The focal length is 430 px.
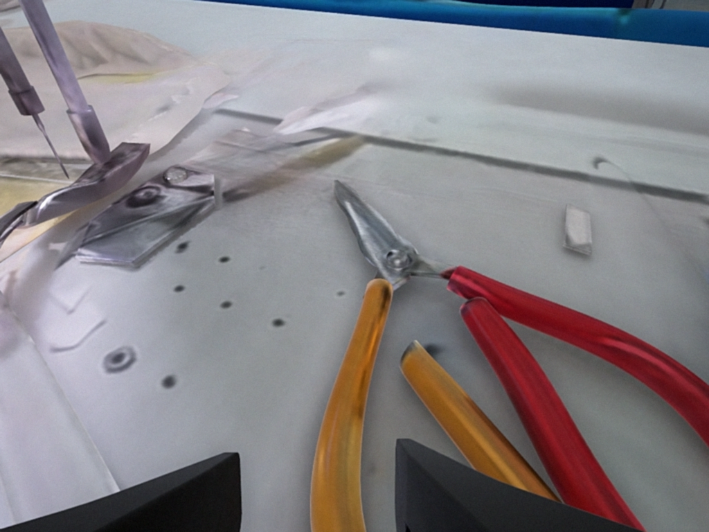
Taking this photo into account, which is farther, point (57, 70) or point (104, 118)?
point (104, 118)

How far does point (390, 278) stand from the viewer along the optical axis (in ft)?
0.44

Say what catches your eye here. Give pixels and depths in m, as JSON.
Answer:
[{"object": "small white block", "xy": [577, 224], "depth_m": 0.161}, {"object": "metal plate", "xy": [166, 190], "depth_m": 0.181}]

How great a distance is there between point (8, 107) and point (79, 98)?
9.6 cm

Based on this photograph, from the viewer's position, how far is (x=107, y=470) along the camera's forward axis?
9.7 cm

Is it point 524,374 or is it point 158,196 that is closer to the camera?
point 524,374

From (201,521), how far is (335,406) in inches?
1.72

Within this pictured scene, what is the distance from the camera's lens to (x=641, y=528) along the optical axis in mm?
80

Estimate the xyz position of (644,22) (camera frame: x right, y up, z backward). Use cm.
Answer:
(33.4, 28.0, -49.1)

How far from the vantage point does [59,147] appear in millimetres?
206

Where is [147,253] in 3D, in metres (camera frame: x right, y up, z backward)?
(-0.075, 0.004, -0.154)

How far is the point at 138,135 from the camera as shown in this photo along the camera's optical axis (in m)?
0.21

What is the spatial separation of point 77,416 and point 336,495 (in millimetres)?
70

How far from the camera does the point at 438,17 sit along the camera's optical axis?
567 mm

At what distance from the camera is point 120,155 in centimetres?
18.7

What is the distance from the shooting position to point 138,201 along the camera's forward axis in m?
0.18

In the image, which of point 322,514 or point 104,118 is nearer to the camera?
point 322,514
